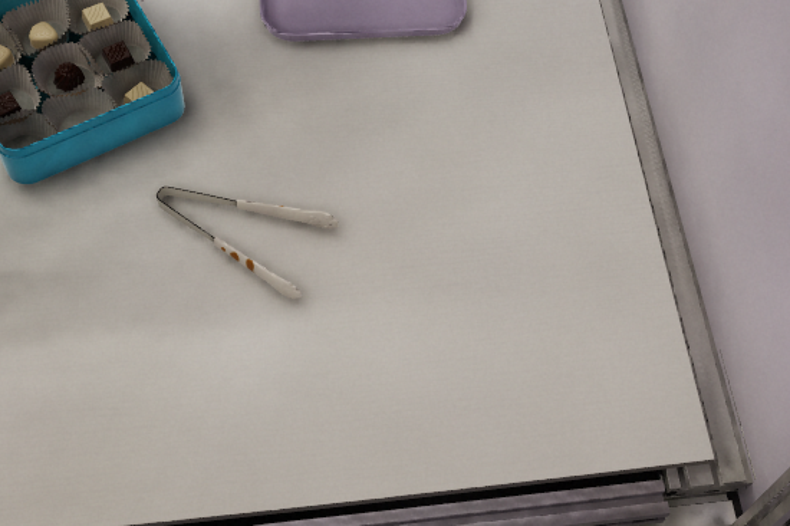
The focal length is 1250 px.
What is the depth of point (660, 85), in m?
1.300
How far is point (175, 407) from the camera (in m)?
1.092
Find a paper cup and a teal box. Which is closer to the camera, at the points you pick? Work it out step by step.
Paper cup: pixel (58, 20), depth ≈ 130.4 cm
Teal box: pixel (22, 165), depth ≈ 117.4 cm
Depths: 117.4 < 130.4
Closer: teal box
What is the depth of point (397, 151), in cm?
125.4
